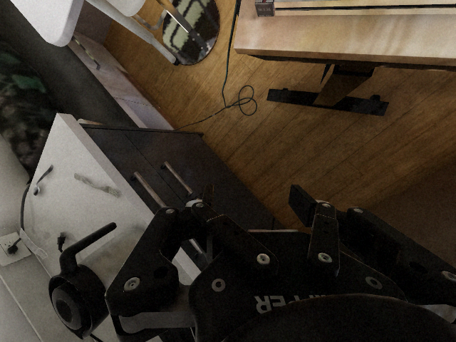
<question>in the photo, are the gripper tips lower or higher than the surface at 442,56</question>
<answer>Lower</answer>
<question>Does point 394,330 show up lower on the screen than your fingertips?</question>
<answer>Yep</answer>
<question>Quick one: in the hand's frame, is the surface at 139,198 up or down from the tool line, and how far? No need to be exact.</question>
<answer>Down 17 cm</answer>
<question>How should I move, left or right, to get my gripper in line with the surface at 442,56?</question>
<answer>Right</answer>
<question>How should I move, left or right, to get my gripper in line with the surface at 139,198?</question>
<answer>Left</answer>
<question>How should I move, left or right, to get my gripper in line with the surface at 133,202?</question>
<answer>Left</answer>
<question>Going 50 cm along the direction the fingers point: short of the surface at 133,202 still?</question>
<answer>Nope</answer>
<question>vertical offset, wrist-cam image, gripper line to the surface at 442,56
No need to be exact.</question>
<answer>Up 17 cm</answer>
